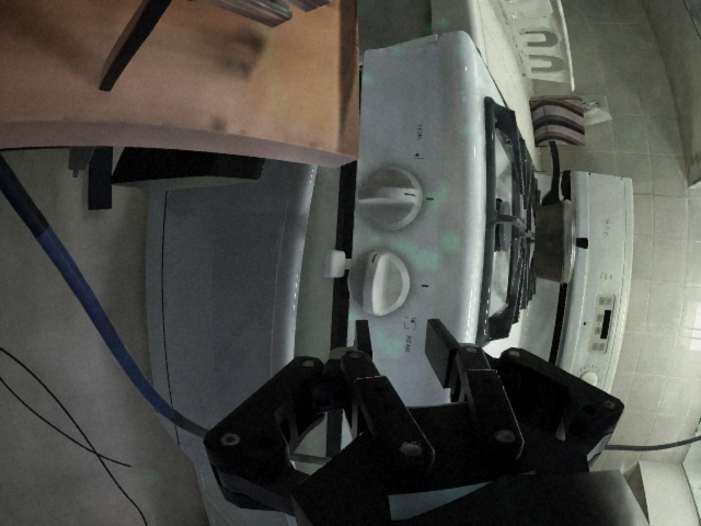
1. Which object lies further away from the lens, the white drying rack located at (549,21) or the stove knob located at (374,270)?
The white drying rack is the more distant one.
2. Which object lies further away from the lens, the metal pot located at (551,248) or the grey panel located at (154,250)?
The grey panel is the more distant one.
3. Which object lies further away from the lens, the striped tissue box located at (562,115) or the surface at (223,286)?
The striped tissue box located at (562,115) is the more distant one.
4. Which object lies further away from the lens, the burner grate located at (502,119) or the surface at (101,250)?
The surface at (101,250) is the more distant one.
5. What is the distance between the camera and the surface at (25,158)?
Around 48 centimetres.
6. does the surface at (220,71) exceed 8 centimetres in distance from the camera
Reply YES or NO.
YES
